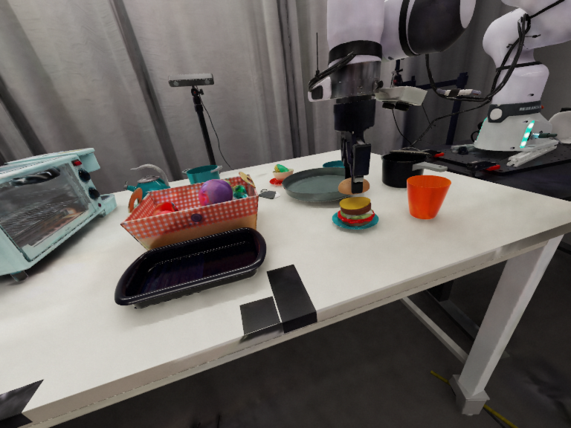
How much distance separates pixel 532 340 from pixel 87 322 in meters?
1.527

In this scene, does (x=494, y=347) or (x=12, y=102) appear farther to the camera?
(x=12, y=102)

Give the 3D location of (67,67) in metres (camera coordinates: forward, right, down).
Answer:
(1.167, -1.160, -0.781)

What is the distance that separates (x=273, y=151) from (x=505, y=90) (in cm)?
123.9

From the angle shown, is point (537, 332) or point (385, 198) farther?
point (537, 332)

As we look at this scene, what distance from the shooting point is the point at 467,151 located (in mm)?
825

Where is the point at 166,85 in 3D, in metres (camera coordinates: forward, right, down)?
(1.293, -0.703, -0.760)

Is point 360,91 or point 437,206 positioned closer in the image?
point 360,91

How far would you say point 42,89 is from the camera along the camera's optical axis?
118.2cm

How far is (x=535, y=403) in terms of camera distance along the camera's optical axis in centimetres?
75.7

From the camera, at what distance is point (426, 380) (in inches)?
33.61

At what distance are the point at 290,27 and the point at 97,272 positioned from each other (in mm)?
1618

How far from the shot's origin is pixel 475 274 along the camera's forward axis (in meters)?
1.290

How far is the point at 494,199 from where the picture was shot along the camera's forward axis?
513 mm

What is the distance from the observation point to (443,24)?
30.9cm

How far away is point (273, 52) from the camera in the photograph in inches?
54.10

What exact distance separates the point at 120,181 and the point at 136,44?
31.55 inches
